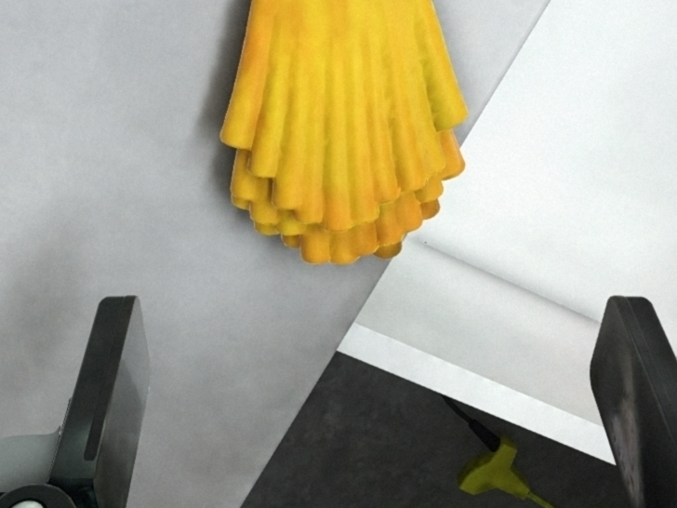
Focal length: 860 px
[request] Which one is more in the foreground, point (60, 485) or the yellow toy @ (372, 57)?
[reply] point (60, 485)
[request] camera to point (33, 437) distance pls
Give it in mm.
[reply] 124 mm
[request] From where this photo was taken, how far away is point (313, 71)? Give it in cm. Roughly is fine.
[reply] 17 cm
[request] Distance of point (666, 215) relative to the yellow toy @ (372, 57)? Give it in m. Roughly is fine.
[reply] 0.26 m
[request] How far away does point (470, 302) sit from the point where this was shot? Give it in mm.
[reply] 365 mm
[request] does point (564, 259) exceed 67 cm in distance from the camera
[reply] no
